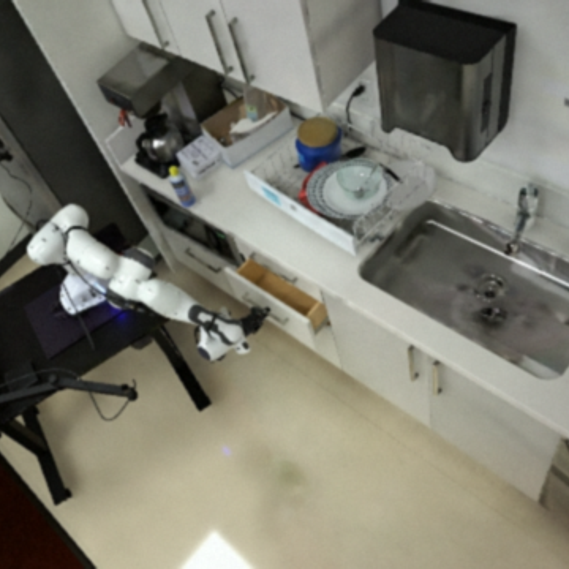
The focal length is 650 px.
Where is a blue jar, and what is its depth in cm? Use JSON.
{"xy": [329, 150], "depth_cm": 246.8}
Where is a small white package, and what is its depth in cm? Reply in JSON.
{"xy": [199, 165], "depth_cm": 270.9}
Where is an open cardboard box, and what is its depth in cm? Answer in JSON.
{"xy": [274, 127], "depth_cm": 267.8}
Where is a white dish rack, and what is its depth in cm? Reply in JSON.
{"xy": [339, 237], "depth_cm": 224.9}
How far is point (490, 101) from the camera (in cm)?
181.7
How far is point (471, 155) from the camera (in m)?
1.941
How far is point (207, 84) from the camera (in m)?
2.715
